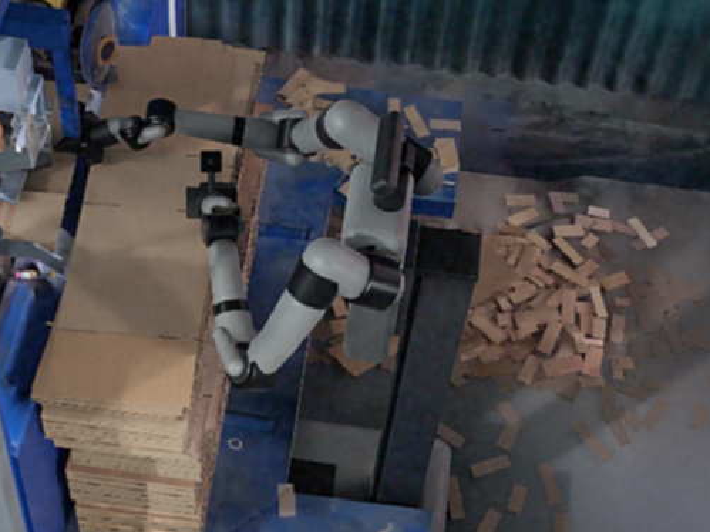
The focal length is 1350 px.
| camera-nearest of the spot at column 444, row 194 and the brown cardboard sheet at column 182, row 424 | the brown cardboard sheet at column 182, row 424 |
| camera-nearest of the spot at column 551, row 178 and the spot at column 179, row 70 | the spot at column 179, row 70 |
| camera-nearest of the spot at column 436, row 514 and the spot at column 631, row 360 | the spot at column 436, row 514 |
